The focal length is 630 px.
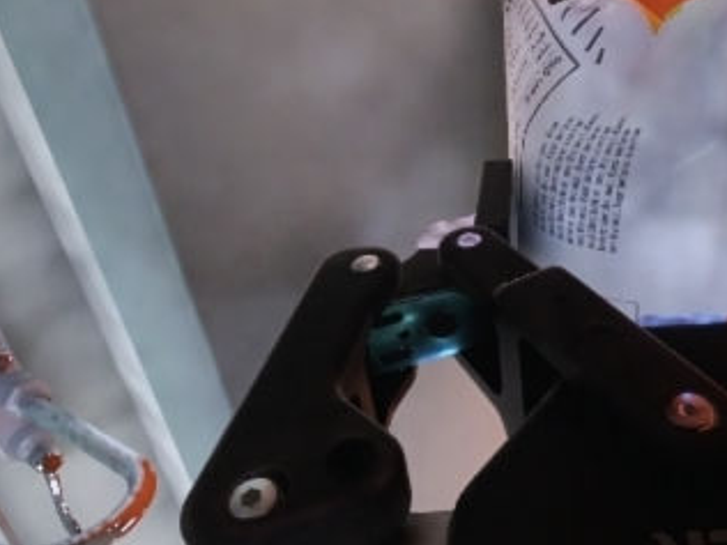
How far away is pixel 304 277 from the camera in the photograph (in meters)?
0.136

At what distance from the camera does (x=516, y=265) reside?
105 mm

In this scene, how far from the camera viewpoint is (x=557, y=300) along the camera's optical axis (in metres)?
0.089

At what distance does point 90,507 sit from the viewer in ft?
2.480

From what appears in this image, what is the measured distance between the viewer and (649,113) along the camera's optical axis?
104 millimetres

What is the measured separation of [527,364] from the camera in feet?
0.319

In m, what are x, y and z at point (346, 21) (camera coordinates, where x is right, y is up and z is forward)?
(0.000, 0.050, 0.128)

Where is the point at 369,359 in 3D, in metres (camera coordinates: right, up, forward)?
(0.004, -0.015, 0.121)

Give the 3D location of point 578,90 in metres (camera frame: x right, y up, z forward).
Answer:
(0.044, 0.036, 0.115)

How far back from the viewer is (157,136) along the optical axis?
10.5 cm

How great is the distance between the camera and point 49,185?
61.0cm

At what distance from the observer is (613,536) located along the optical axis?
0.210 feet
